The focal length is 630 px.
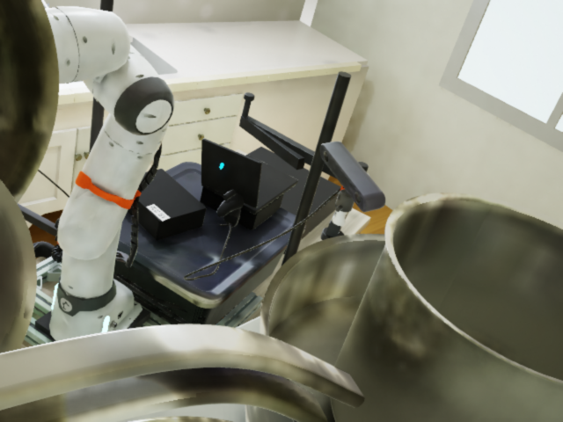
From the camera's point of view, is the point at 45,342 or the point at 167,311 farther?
the point at 167,311

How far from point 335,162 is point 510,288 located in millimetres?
547

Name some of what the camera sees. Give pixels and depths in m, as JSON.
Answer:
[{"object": "laptop", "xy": [231, 168], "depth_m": 1.631}]

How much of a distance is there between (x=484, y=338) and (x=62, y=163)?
2397 mm

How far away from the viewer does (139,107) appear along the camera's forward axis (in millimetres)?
999

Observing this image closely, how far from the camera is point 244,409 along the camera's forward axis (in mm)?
437

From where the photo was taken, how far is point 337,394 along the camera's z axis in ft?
1.08

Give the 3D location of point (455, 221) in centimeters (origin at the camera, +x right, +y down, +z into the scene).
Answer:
(12.6, 0.7, 45.3)

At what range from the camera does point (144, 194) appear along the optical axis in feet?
5.37

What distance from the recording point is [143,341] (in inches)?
10.14

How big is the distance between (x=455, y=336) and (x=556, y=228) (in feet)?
0.56

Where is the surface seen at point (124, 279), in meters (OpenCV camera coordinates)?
(-0.389, 0.169, 1.555)

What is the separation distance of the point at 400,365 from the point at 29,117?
28.5 centimetres

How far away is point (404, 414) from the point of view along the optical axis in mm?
357

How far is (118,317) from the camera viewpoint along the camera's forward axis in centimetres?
146.6

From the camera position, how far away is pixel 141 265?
1.49 metres

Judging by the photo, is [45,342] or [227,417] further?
[45,342]

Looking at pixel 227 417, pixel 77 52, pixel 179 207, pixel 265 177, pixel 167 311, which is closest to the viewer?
pixel 227 417
